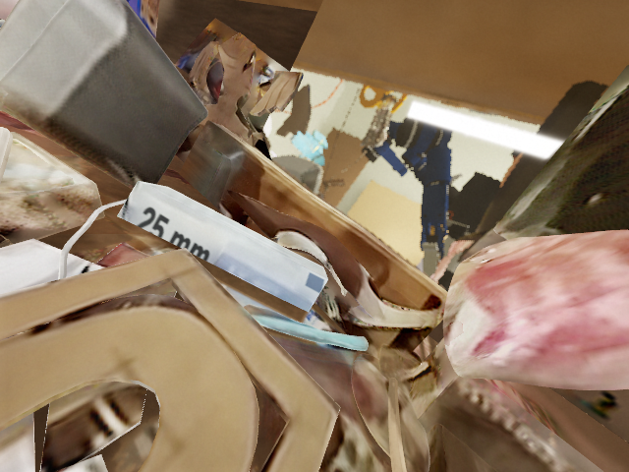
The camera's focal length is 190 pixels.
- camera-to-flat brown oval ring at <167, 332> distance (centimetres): 7.1
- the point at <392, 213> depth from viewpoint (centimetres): 17.3
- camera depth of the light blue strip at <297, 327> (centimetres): 11.2
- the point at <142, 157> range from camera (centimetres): 14.3
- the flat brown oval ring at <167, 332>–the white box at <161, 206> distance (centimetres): 7.2
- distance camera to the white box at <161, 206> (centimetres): 10.7
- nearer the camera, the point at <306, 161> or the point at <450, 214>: point at <450, 214>
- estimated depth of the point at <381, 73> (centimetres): 18.2
